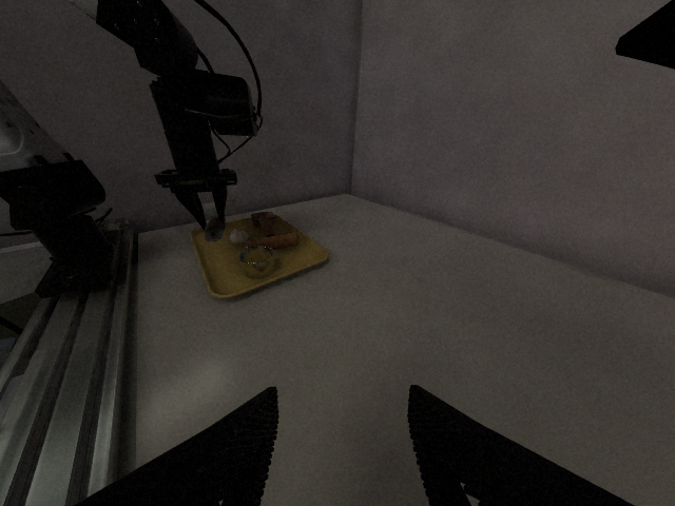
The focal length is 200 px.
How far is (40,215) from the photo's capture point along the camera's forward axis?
10.37 inches

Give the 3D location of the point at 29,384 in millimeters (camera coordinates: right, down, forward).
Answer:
(-294, 125, 186)

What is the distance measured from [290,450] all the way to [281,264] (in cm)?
27.5

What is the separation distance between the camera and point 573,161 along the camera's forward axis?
1.342 ft

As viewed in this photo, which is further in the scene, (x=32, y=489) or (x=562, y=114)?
(x=562, y=114)

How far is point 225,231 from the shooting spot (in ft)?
1.65

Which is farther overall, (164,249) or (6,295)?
(164,249)

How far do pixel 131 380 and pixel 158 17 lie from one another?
0.39 m

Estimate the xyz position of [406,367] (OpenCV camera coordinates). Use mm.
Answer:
(79, 131, 224)

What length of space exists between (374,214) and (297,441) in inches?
23.26

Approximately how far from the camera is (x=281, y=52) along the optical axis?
1.766 feet

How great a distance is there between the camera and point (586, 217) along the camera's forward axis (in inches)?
16.48

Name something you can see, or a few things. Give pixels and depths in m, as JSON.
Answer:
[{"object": "wooden double-ended rolling pin", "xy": [256, 219], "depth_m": 0.504}, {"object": "round ring cutter", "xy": [263, 254], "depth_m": 0.383}]

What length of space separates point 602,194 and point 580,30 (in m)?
0.30

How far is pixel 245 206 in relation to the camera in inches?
25.32

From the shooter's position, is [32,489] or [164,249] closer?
[32,489]

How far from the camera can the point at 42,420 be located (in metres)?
0.17

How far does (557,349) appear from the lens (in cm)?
24.9
